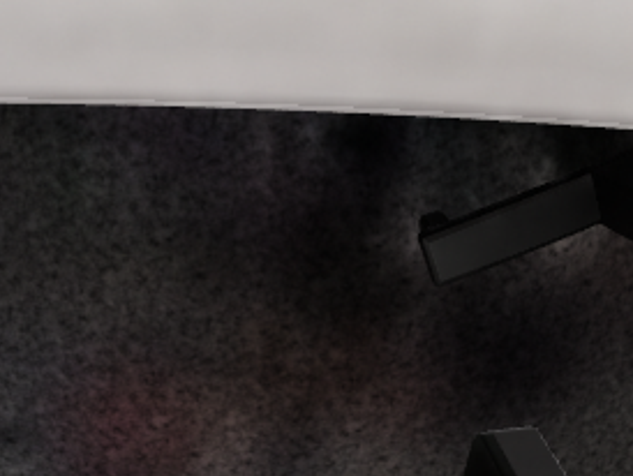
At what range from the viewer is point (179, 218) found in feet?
2.988

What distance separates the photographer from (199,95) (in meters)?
0.075

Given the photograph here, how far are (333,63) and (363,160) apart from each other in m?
0.848

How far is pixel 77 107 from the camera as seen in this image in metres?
0.861

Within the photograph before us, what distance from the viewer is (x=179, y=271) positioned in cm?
92.8

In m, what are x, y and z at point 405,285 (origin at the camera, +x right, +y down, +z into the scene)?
(0.117, 0.062, 0.966)

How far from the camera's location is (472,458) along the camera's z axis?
7.7 centimetres

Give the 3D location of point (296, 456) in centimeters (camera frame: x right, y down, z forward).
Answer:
(-2.1, 30.8, 101.5)

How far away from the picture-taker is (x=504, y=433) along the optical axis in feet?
0.248

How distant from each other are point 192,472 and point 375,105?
100.7 cm

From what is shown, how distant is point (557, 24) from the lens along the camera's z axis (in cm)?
7.7

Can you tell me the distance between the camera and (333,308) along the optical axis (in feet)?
3.160

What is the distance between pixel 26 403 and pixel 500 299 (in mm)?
666

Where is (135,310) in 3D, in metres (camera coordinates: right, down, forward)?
(-0.234, 0.096, 0.935)

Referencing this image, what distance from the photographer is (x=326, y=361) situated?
98.2 centimetres
